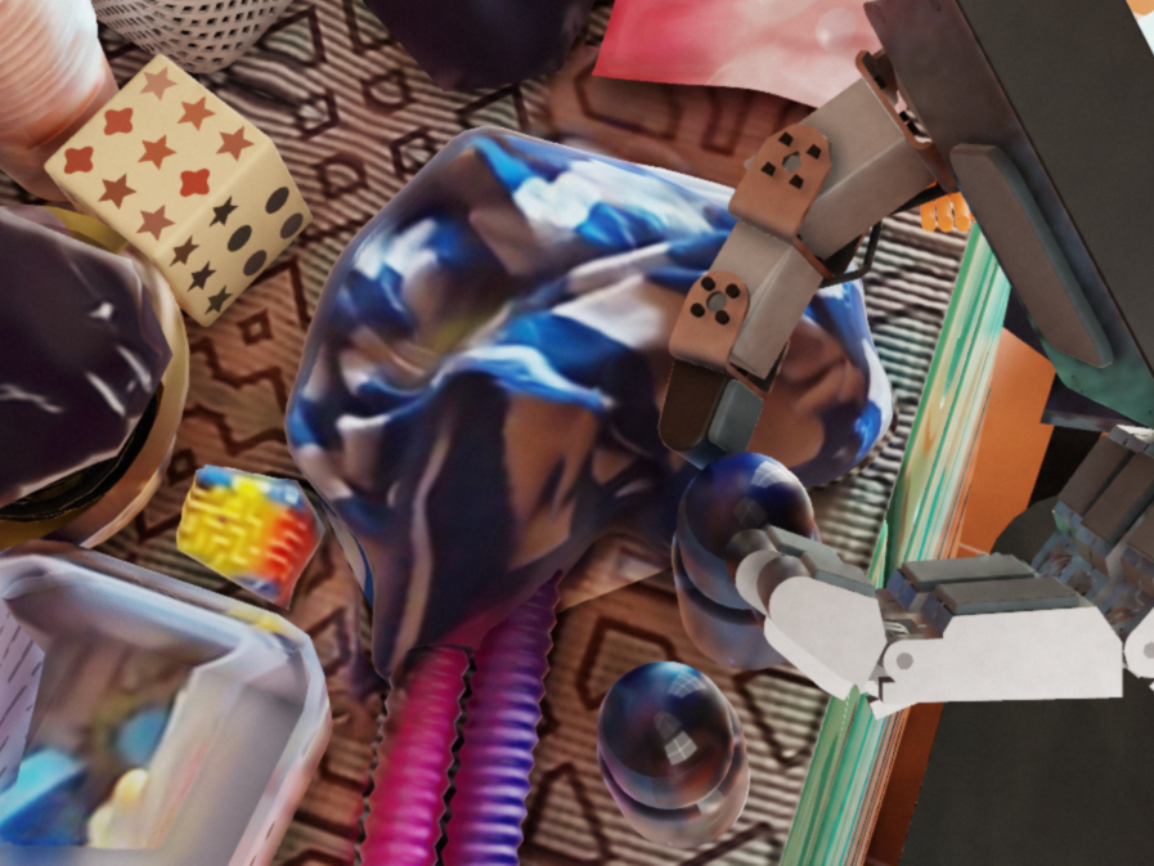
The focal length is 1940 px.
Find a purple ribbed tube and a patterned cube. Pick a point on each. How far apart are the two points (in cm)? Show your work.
Purple ribbed tube: pixel (488, 830), depth: about 59.1 cm
Patterned cube: pixel (151, 182), depth: about 64.3 cm
Difference in the image plane: about 23.4 cm
Depth difference = 64.3 - 59.1 = 5.2 cm
Total distance = sqrt(difference in the image plane^2 + depth difference^2) = sqrt(23.4^2 + 5.2^2) = 24.0 cm
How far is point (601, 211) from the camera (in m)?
0.62
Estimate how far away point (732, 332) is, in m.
0.54
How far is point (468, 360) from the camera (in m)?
0.60
